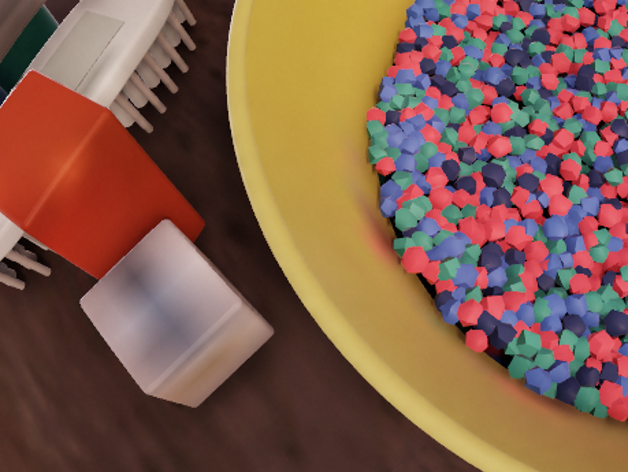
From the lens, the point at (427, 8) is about 0.147 metres away.
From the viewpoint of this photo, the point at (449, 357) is 0.099 metres away.
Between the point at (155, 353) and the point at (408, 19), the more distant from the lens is the point at (408, 19).
